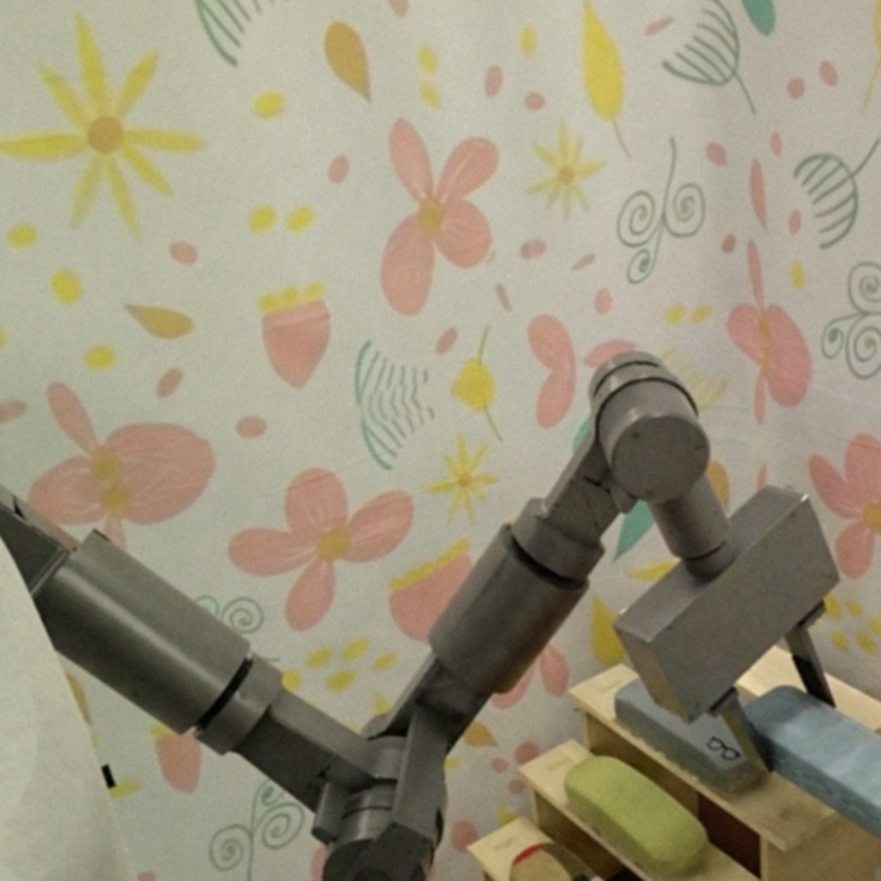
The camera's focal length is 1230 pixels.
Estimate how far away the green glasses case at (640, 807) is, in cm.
109.3
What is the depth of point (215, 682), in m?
0.751
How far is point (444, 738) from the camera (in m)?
0.838
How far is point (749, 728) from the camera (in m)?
0.918
